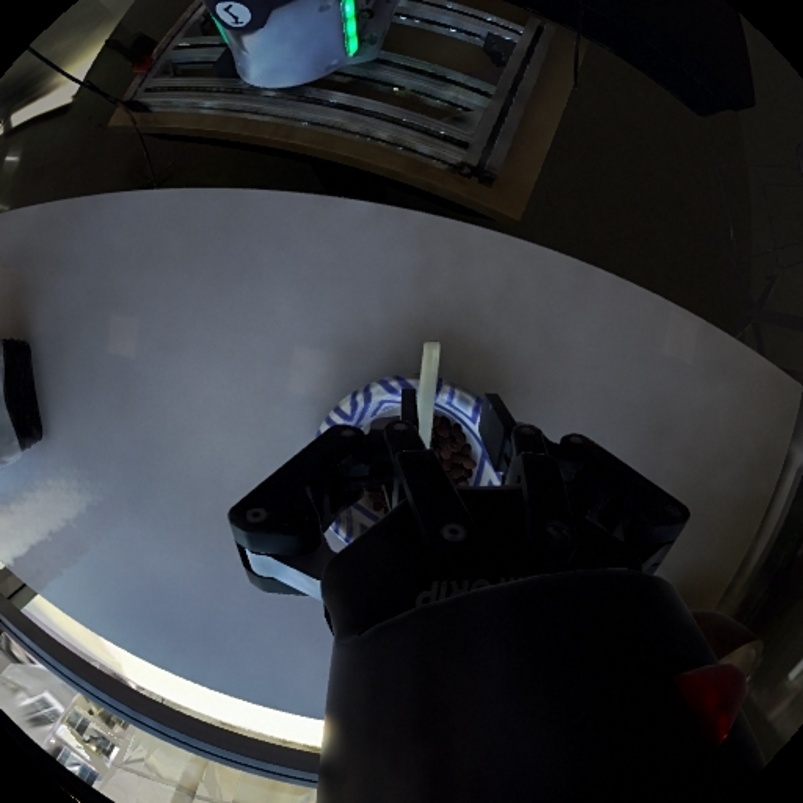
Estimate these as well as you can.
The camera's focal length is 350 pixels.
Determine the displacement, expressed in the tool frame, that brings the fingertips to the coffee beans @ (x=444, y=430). 1.1 centimetres right / 5.6 centimetres down / 8.1 centimetres forward
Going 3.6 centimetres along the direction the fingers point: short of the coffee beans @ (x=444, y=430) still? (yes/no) yes
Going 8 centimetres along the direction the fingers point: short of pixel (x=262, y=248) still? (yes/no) yes
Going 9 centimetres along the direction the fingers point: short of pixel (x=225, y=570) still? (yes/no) no
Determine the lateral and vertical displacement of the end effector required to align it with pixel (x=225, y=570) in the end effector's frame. 20.5 centimetres left / 21.1 centimetres down
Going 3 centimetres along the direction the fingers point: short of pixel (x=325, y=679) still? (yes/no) no
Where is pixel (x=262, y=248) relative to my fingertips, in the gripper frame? 13.3 centimetres left / 8.4 centimetres up / 12.3 centimetres forward
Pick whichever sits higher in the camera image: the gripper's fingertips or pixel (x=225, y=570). the gripper's fingertips
